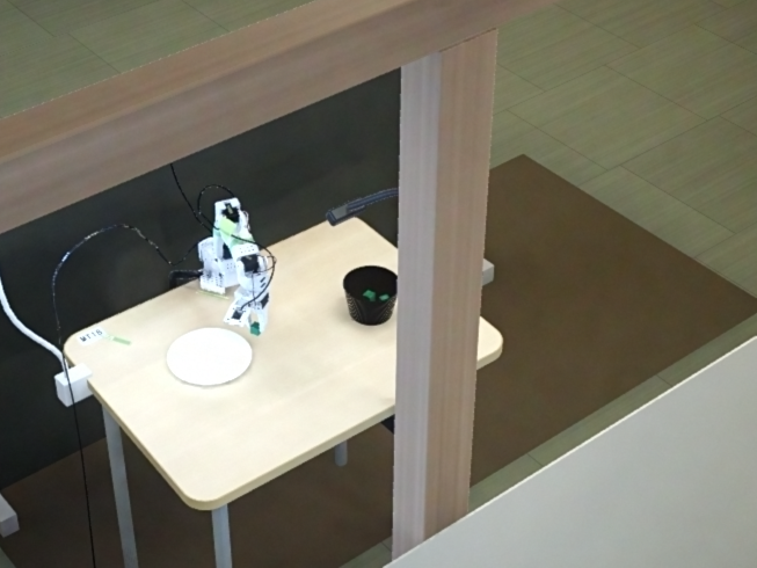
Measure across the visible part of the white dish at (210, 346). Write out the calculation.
True size ≈ 17.7 cm
Opposite edges: (168, 356), (251, 356)
Size in the image = 251 - 168 = 83 px
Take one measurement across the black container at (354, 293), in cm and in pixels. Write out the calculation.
True size ≈ 13.9 cm
Opposite edges: (369, 265), (369, 325)
Size in the image = 325 - 265 = 60 px
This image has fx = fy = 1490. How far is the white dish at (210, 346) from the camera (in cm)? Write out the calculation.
Depth = focal length * true size / size in the image = 1490 * 17.7 / 83 = 317.7 cm
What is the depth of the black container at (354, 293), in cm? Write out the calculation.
Depth = focal length * true size / size in the image = 1490 * 13.9 / 60 = 345.2 cm
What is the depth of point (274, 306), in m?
3.321
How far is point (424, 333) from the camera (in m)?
1.937
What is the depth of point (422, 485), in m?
2.098
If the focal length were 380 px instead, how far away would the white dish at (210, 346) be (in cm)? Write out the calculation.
Depth = focal length * true size / size in the image = 380 * 17.7 / 83 = 81.0 cm
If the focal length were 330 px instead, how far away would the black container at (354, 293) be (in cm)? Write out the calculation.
Depth = focal length * true size / size in the image = 330 * 13.9 / 60 = 76.5 cm
